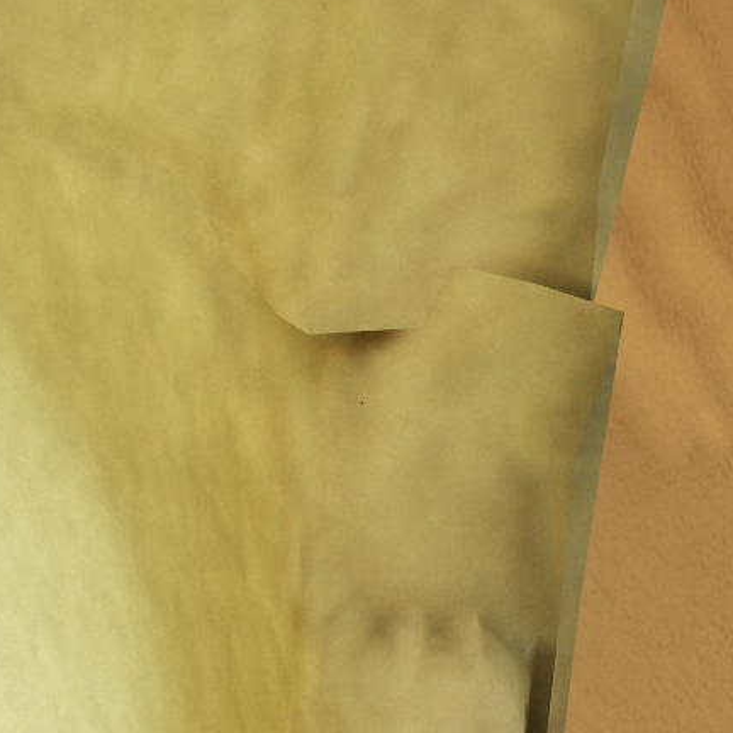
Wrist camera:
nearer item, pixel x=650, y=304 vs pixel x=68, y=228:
Pixel x=68, y=228
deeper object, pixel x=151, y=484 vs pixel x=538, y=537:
Pixel x=151, y=484
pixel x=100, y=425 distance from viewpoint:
120 millimetres
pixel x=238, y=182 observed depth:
97 millimetres
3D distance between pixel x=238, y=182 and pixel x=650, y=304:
246 millimetres
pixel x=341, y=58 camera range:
93 millimetres
